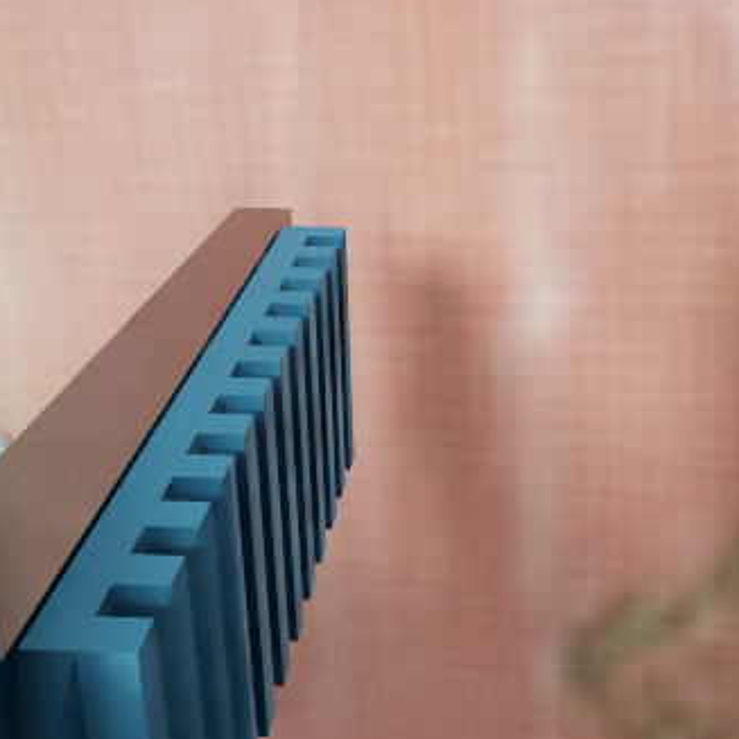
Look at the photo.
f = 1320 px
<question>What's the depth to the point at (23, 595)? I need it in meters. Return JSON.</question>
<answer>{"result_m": 0.045}</answer>
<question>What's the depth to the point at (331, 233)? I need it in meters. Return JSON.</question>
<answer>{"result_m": 0.083}</answer>
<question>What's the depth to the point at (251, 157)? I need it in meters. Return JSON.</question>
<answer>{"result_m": 0.121}</answer>
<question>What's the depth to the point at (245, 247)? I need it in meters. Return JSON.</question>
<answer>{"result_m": 0.079}</answer>
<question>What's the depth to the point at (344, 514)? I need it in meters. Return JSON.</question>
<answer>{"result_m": 0.128}</answer>
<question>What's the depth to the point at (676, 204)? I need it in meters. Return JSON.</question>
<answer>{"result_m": 0.110}</answer>
